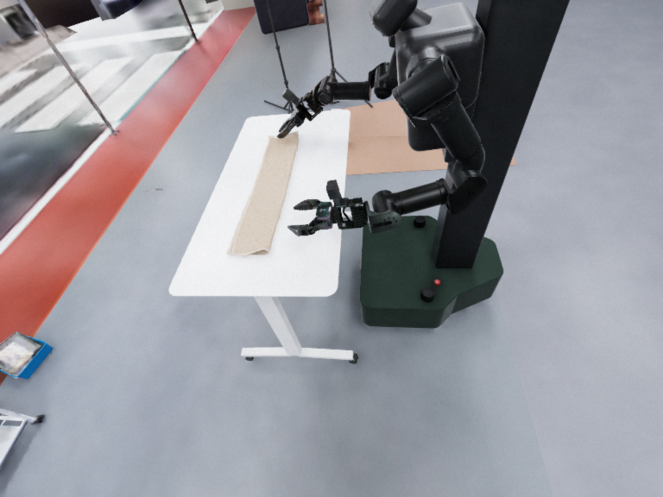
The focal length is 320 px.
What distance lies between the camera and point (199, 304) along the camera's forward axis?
6.735 feet

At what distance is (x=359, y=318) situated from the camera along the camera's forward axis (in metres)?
1.84

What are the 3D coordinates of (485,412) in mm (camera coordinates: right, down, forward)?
(699, 742, 1466)

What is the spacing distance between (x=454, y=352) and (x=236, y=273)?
3.857 ft

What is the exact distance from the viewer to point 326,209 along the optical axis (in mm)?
1061

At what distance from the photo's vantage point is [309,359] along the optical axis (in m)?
1.73

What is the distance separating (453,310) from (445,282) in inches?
6.91

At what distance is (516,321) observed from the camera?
170.8cm

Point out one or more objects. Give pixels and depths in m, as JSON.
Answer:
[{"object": "rack", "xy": [38, 419], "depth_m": 1.683}, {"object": "blue bin", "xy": [21, 355], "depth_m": 1.888}, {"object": "long beige towel", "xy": [262, 221], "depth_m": 1.282}]

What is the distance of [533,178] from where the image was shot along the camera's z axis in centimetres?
235.4

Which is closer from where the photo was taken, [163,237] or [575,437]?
[575,437]

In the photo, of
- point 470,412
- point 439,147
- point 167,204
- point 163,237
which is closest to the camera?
point 439,147

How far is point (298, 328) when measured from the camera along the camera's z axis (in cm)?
185.4

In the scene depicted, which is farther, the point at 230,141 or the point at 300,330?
the point at 230,141

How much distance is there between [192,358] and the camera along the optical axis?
182.5cm

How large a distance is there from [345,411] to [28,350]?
191.6cm

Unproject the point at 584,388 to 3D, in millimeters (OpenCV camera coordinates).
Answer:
(1153, 638, 1471)

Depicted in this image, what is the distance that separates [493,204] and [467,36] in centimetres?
65.1
